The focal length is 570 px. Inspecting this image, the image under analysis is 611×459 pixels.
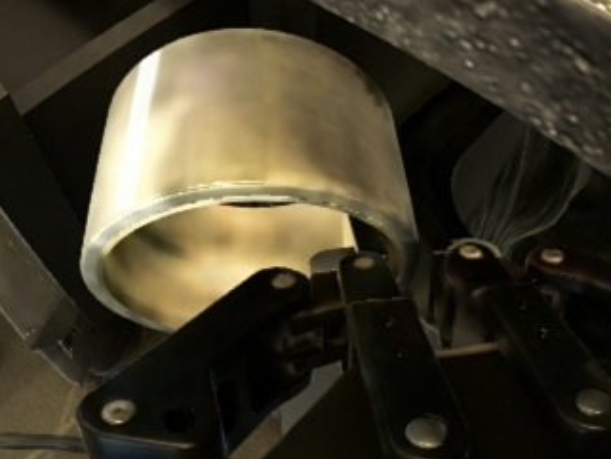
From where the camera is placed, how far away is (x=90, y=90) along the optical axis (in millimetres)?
185

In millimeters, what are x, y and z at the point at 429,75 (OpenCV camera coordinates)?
(74, -90, 323)

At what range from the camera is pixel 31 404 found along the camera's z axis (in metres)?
0.87

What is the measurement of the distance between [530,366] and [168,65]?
0.345ft

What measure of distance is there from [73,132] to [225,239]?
68 millimetres

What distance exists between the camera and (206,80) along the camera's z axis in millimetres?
126

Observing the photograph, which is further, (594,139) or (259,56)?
(259,56)

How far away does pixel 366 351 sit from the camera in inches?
3.51

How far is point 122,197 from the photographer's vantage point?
0.389 ft

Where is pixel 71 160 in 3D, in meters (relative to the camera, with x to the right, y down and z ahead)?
(-0.088, -0.025, 0.199)

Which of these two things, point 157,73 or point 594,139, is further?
point 157,73

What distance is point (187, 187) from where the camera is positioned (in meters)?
0.11

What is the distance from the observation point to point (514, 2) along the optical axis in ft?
0.31

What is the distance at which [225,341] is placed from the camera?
10.0 centimetres

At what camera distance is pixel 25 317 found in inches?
33.93

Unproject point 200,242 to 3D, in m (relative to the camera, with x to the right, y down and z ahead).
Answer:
(-0.035, 0.005, 0.189)

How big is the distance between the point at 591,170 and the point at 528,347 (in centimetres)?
58.4

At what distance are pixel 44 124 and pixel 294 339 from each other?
0.12m

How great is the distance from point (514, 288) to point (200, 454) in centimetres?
6.4

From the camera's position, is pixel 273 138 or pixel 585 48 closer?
pixel 585 48

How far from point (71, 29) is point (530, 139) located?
1.196ft
